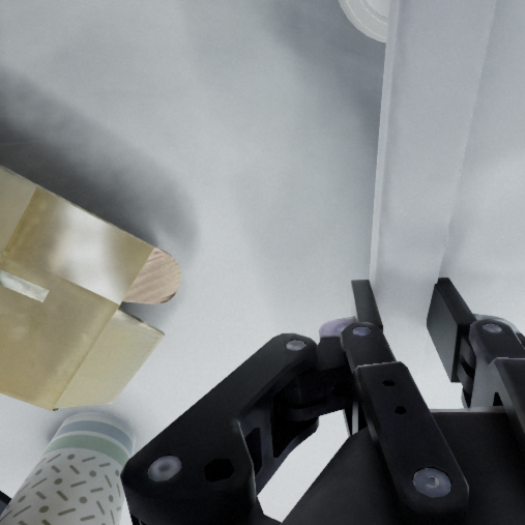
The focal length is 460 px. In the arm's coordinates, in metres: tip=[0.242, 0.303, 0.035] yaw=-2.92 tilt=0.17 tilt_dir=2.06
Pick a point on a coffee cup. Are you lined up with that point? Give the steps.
Coffee cup: at (63, 499)
Where the gripper would land: (355, 181)
Gap right in the image ≈ -0.199 m
Gap up in the image ≈ -0.180 m
Image right, in the arm's axes = (cos(yaw), sin(yaw)) = (cos(-2.92), sin(-2.92)) = (-0.976, -0.220)
Image up, in the arm's axes = (-sin(yaw), cos(yaw)) = (0.220, -0.976)
Move = gap right × image right + gap up × image up = -0.199 × (-0.976, -0.220) + (-0.180) × (0.220, -0.976) = (0.155, 0.219) m
Goal = tip + move = (0.242, 0.303) + (0.155, 0.219) = (0.397, 0.522) m
Length of the move = √(0.155² + 0.219²) = 0.268 m
Lined up (within 0.02 m)? 0.268 ≥ 0.02, so no
